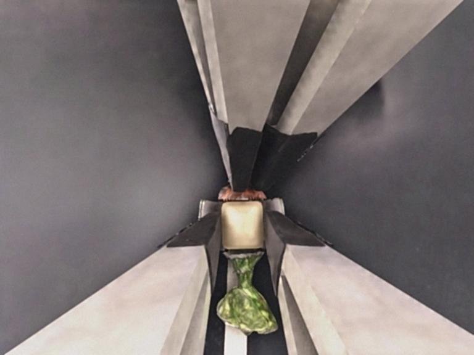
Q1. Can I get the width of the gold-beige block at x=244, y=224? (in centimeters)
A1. I'd put it at 1.5 cm.

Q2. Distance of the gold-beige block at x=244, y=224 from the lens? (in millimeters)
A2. The camera is 81 mm from the gold-beige block at x=244, y=224.

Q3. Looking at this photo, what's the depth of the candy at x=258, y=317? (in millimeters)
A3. Depth: 79 mm.

